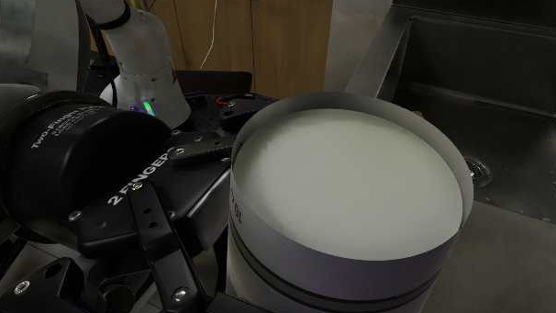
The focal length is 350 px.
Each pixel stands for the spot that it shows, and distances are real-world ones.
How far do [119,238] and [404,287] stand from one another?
10.1cm

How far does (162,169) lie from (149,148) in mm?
20

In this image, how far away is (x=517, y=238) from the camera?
513 millimetres

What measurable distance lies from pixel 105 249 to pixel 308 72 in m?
1.872

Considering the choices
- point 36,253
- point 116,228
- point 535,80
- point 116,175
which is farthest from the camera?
point 36,253

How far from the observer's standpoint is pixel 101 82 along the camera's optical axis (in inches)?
41.05

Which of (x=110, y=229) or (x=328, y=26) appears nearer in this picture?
(x=110, y=229)

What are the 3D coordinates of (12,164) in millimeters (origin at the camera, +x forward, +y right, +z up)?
(160, -121, -4)

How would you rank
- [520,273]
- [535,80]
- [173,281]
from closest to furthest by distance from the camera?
[173,281], [520,273], [535,80]

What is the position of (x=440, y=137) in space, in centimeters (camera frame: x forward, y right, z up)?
(10.7, 5.0, 0.6)

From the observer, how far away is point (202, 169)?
0.507ft

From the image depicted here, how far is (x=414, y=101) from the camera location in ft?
4.012

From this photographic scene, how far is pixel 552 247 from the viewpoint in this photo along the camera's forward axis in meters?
0.502

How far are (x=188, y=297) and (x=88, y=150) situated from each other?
0.278 feet

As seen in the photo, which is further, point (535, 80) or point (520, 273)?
point (535, 80)

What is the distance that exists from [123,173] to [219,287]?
1.192 m

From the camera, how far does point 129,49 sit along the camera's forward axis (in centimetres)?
67.3

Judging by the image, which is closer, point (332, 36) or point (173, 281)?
point (173, 281)

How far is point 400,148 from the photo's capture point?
110mm

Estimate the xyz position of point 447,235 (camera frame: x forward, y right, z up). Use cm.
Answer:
(8.6, 4.2, -2.0)

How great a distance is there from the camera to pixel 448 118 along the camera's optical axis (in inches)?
45.48

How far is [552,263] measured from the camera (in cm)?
48.2

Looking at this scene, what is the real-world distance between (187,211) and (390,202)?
7.7cm
